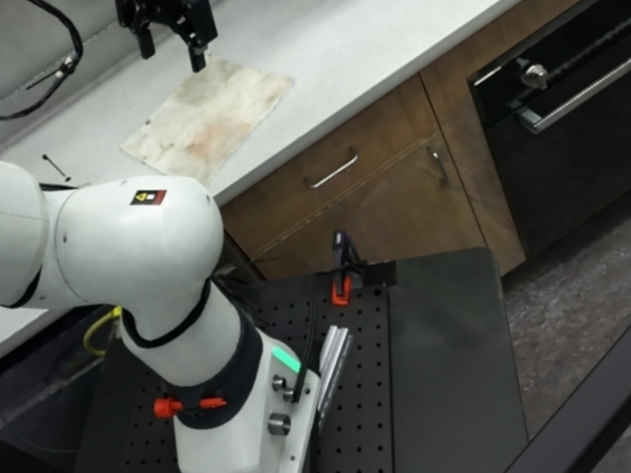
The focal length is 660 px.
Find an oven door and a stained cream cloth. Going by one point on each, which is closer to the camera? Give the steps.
Oven door: at (573, 141), depth ≈ 142.3 cm
Stained cream cloth: at (194, 137), depth ≈ 128.9 cm
Depths: 128.9 < 142.3
Closer: stained cream cloth
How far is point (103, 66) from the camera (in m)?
1.618
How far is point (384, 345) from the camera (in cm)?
83.7
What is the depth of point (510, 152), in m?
1.368
